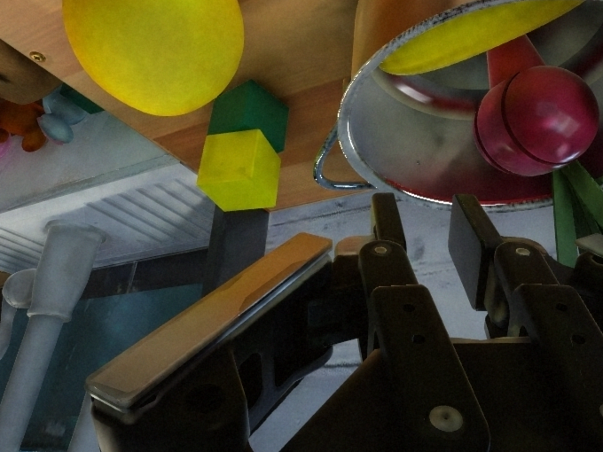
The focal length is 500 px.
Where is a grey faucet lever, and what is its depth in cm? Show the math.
Location: (22, 285)
Opposite edges: (2, 357), (22, 270)
Apparent size = sqrt((22 - 2)^2 + (357 - 270)^2) = 89 px
True size: about 7.1 cm
Distance = focal length * true size / apparent size = 500 * 7.1 / 89 = 39.9 cm
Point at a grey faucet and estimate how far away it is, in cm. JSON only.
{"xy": [43, 335], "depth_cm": 38.4}
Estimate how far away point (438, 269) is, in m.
0.311
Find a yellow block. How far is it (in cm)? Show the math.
Location: (238, 167)
Opposite edges: (197, 174), (280, 166)
Apparent size = sqrt((280 - 197)^2 + (174 - 166)^2) = 83 px
True size: about 4.2 cm
Distance = focal length * true size / apparent size = 500 * 4.2 / 83 = 25.3 cm
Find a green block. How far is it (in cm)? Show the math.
Location: (241, 115)
Opposite edges: (213, 103), (287, 122)
Apparent size = sqrt((287 - 213)^2 + (122 - 103)^2) = 76 px
True size: about 4.0 cm
Distance = focal length * true size / apparent size = 500 * 4.0 / 76 = 26.3 cm
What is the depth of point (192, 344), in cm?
8.5
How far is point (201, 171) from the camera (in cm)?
24.2
